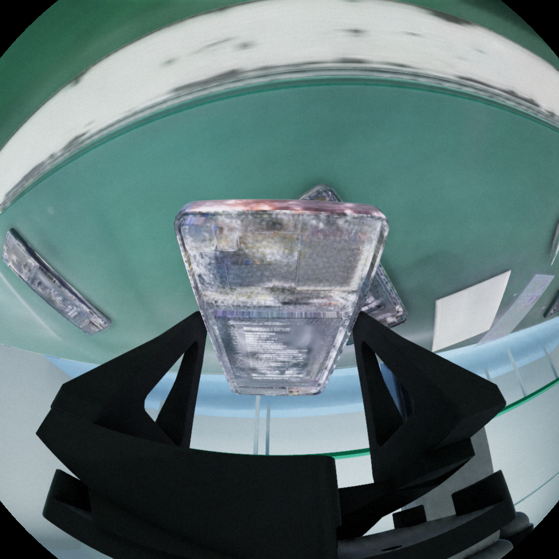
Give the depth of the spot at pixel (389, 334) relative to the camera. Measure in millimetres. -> 84 millimetres
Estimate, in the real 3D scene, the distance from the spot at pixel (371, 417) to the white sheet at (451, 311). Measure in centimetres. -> 19.7 centimetres
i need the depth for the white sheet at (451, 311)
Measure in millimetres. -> 218 millimetres
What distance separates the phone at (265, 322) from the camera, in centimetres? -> 11.3 centimetres
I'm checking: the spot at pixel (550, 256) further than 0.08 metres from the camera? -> yes
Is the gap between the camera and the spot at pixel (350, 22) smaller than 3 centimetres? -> no
